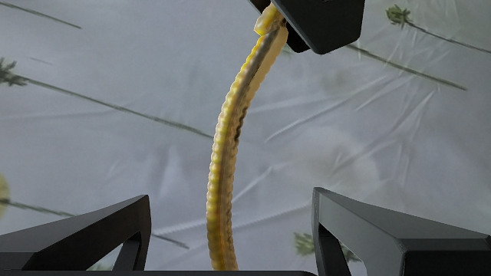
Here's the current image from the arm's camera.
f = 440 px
**Starting from the current fingertip position, how should the arm move in the gripper frame to reach the spot at (258, 4) (cm)? Number only. Use signs: + is right and up and forward.**
1.0, 6.8, 1.3

**How much should the end effector move right or left, up or down, and forward or back to get to the spot at (301, 50) (cm)? Number only. Count right and up and forward as positive.**
2.4, 5.3, 1.4

